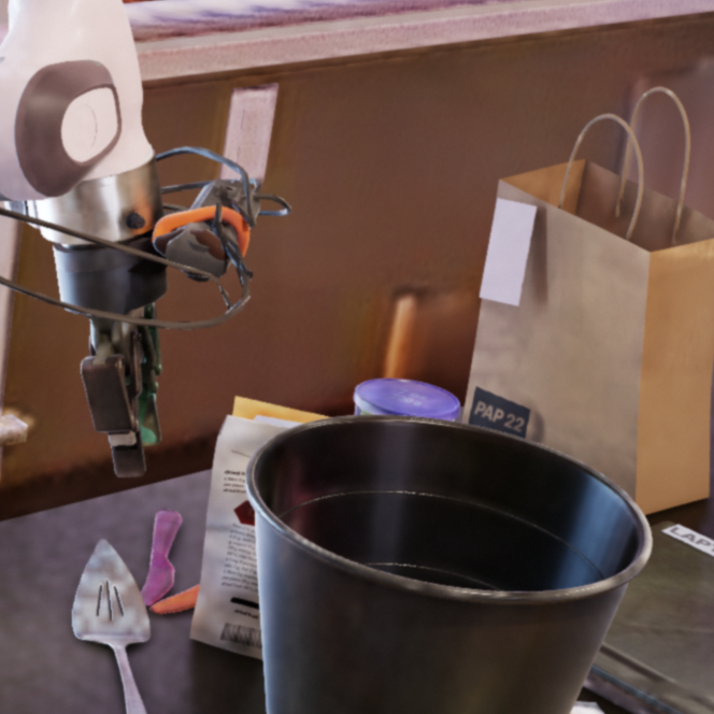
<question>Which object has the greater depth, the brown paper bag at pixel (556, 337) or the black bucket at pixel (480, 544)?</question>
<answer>The brown paper bag.</answer>
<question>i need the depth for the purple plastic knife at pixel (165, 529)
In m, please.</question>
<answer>2.31 metres.</answer>
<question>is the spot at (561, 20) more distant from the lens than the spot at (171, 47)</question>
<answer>Yes.</answer>
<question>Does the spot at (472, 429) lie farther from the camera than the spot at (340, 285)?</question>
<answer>No.</answer>
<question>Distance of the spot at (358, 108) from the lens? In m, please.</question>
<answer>3.26 metres.</answer>
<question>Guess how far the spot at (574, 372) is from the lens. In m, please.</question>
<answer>2.50 metres.</answer>
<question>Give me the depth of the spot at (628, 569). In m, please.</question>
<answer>1.77 metres.</answer>
